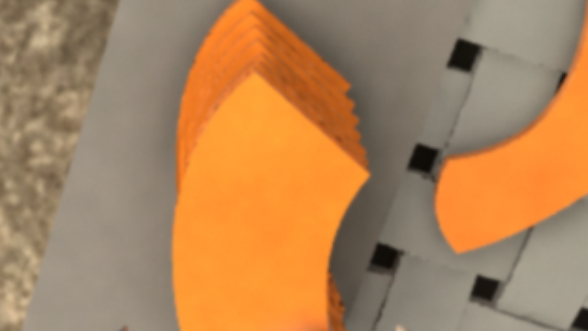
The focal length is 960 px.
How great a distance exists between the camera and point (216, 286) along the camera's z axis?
9.93 inches

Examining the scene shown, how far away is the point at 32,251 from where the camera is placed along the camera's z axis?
698 millimetres

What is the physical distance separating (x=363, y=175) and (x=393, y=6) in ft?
0.192

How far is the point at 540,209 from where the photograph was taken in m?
0.290

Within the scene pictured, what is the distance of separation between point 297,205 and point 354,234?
0.054 meters

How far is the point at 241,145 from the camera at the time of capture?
0.790 feet

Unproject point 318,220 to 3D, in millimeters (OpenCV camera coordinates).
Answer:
(6, 14, 247)

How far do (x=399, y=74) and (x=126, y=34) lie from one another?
80 mm

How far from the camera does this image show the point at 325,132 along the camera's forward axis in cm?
24.3

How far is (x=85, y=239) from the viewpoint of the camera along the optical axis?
295 millimetres

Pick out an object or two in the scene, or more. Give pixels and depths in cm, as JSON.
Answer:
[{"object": "orange curved scale", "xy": [269, 183], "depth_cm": 24.4}]

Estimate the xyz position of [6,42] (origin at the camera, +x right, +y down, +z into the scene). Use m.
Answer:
(-0.200, -0.085, 0.651)

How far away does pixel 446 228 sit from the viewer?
291mm

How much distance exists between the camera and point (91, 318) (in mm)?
303

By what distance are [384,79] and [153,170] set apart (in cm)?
7.4
